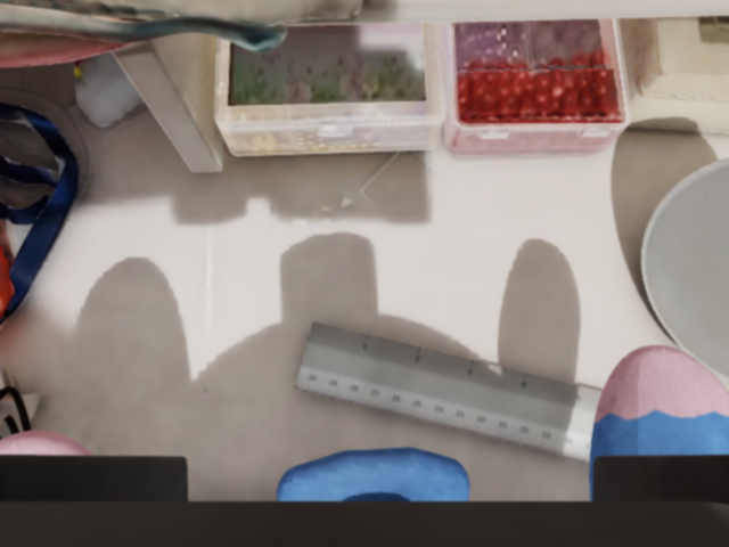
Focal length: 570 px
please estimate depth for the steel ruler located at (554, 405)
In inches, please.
10.3 in
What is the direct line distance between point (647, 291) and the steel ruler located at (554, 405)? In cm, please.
7.0 cm
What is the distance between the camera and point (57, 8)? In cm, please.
15.8 cm
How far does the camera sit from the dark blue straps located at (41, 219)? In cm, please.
27.3 cm
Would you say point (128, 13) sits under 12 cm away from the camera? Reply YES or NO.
NO
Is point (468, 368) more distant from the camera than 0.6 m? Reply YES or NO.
NO
